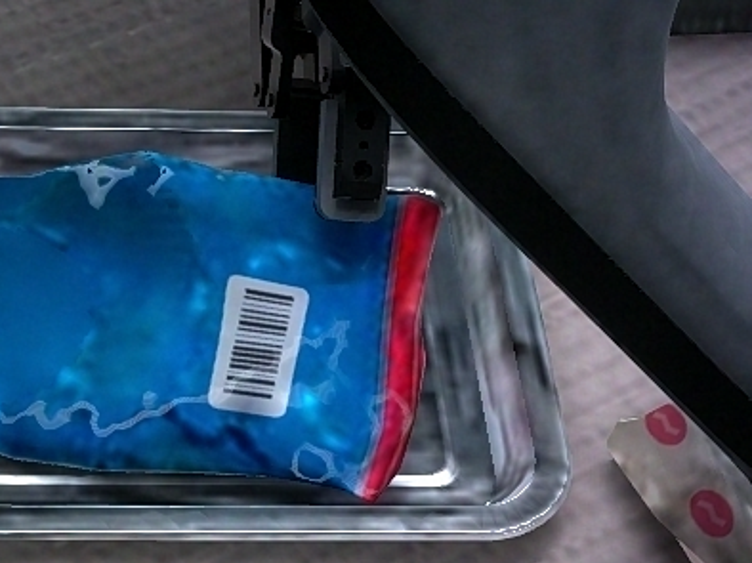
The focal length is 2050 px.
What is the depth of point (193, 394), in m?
0.641
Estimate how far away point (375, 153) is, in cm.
64.8
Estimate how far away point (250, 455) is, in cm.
63.8
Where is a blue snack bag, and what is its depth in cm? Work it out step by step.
Pixel: (163, 310)
Edge pixels: (108, 471), (145, 153)
Span in the image = √((145 − 108)² + (471 − 153)²) = 320 px
Real span ≈ 10.4 cm
Depth = focal length × real span ÷ span in the image = 2050 × 10.4 ÷ 320 = 66.6 cm
